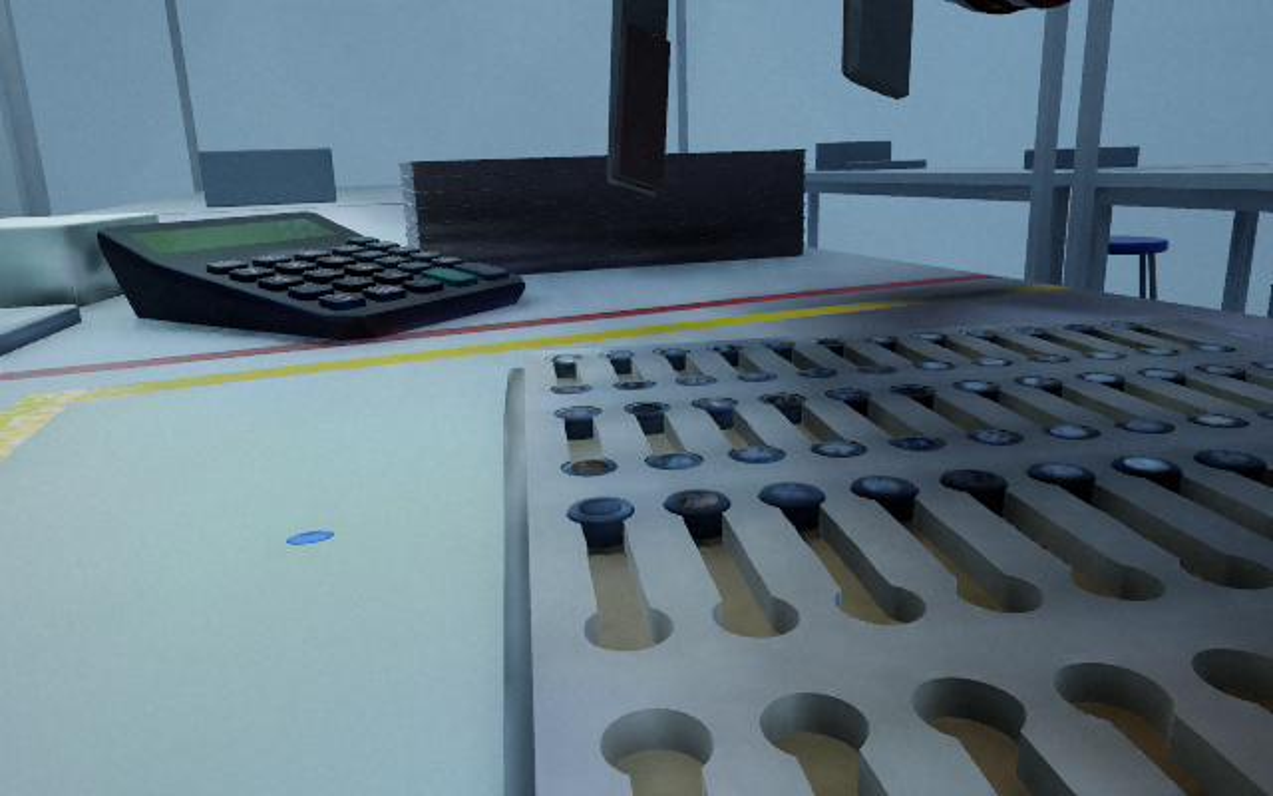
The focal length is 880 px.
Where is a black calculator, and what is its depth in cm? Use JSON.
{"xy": [172, 271], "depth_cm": 35.4}
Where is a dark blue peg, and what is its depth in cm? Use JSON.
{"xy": [603, 528], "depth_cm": 13.6}
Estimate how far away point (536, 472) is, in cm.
16.0
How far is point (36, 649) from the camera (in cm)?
11.8
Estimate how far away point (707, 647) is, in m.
0.101
